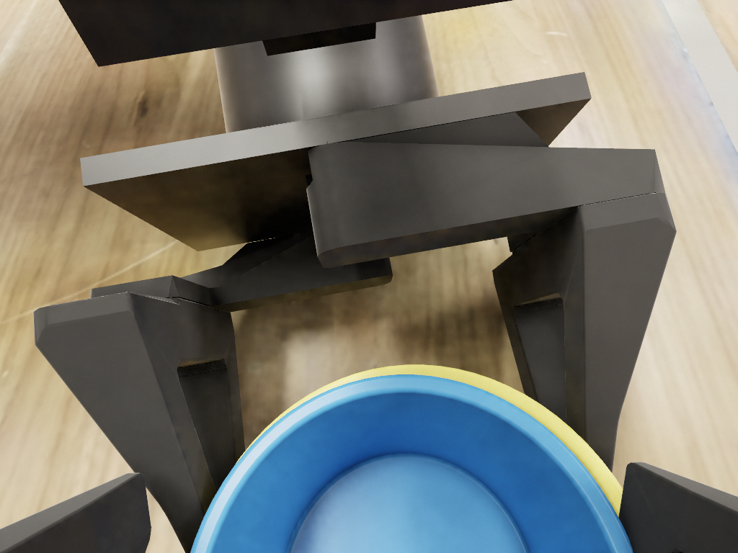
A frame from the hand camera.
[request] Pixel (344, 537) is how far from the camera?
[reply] 0.13m
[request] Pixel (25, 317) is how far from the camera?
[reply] 0.18m
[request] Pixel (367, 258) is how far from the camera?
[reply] 0.11m
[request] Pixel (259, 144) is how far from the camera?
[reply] 0.10m
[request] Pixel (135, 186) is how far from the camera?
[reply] 0.10m
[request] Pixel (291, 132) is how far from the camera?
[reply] 0.10m
